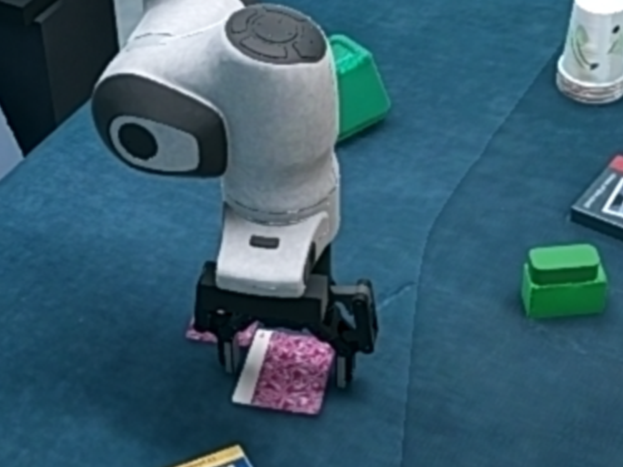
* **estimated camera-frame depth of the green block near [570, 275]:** 129cm
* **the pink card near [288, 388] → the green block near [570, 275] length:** 26cm
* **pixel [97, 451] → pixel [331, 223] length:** 27cm
